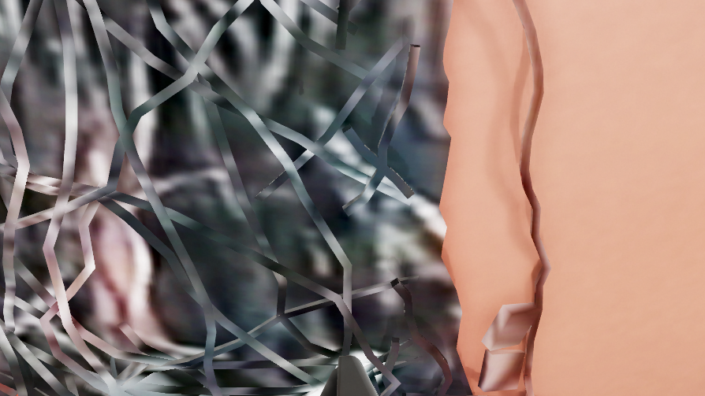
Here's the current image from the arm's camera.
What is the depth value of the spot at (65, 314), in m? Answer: Maybe 0.101 m.
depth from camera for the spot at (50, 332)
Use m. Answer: Maybe 0.105 m.
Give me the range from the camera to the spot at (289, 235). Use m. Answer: About 0.107 m.
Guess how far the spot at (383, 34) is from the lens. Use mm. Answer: About 94 mm.
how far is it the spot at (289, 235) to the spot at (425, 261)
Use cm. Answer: Approximately 2.5 cm.
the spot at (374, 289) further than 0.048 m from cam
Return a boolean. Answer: true
